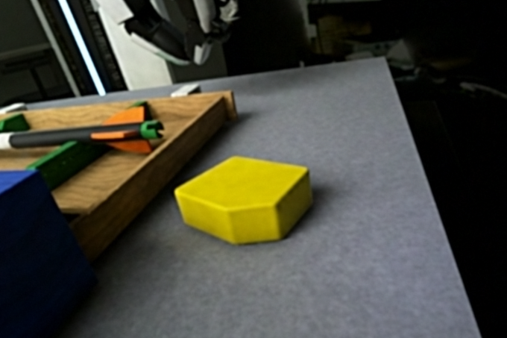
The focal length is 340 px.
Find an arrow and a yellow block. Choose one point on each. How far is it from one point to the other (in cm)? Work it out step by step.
Arrow: pixel (130, 137), depth ≈ 20.9 cm
Yellow block: pixel (268, 201), depth ≈ 13.4 cm
Gap in the image plane ≈ 8.7 cm
Depth gap = 20.9 - 13.4 = 7.5 cm
Total distance = √(gap in the image plane² + depth gap²) = √(8.7² + 7.5²) = 11.5 cm
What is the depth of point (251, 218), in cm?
13.6
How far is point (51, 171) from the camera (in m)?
0.203
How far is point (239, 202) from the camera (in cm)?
13.7
